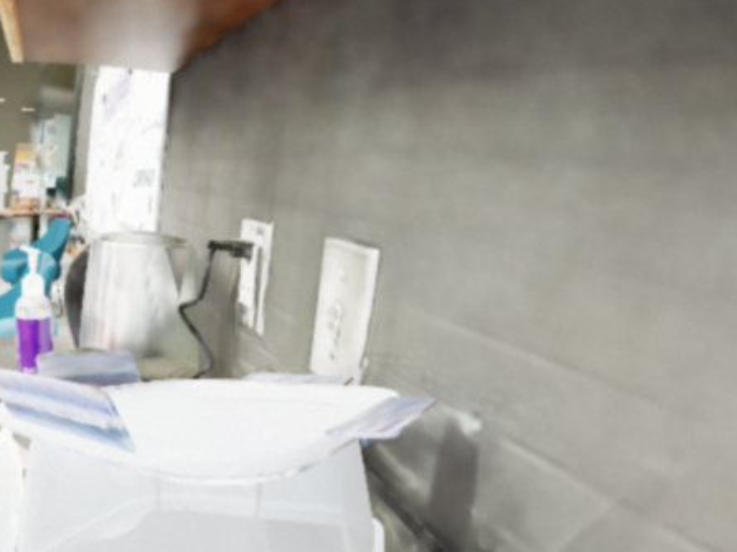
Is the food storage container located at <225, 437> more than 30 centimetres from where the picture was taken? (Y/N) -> N
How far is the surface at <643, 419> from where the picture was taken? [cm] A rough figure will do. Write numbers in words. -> eighteen centimetres
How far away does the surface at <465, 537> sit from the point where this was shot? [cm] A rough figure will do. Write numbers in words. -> twenty-six centimetres
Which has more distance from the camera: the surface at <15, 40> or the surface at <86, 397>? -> the surface at <15, 40>
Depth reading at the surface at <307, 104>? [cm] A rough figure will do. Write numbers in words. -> forty centimetres
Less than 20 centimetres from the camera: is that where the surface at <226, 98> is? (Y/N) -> N
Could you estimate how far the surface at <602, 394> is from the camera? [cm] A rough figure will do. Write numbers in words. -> twenty centimetres
